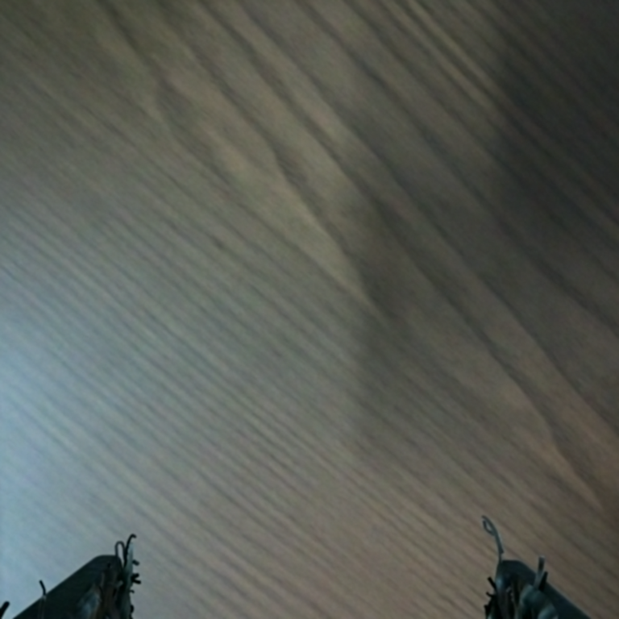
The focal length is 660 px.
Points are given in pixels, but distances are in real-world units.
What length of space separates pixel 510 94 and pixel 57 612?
222mm

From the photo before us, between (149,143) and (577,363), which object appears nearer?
(149,143)

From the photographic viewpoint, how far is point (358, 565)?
223mm

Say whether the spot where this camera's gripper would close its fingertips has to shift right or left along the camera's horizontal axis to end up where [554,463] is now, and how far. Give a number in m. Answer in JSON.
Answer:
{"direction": "right", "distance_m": 0.088}

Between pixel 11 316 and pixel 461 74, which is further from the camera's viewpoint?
pixel 461 74

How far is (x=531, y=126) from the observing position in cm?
23.6

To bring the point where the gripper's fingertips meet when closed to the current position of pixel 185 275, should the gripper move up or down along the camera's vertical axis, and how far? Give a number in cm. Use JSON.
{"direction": "up", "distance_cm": 4.9}

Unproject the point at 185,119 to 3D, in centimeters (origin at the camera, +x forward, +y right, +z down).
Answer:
(21.7, -4.1, -6.3)

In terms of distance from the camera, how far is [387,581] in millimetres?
225

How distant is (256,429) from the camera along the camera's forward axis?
8.62 inches

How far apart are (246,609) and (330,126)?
165 millimetres

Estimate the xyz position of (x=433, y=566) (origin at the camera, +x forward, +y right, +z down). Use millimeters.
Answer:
(227, 43, 89)

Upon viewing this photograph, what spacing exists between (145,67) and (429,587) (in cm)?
20.0

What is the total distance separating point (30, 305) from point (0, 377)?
0.96 inches

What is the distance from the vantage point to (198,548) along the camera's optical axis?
0.215 m

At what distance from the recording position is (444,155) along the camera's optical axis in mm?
231

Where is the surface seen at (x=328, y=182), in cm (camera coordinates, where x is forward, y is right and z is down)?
(22.4, 0.6, -4.3)

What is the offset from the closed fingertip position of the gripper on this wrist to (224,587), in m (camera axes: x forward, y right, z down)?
(0.129, -0.028, 0.054)

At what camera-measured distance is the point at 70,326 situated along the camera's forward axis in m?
0.210

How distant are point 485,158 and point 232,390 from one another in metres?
0.120

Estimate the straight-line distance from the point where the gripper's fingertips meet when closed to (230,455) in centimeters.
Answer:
13.4

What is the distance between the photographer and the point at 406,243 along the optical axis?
0.748ft

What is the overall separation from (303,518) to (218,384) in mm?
54

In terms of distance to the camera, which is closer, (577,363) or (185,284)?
(185,284)

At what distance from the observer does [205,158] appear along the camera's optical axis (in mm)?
218
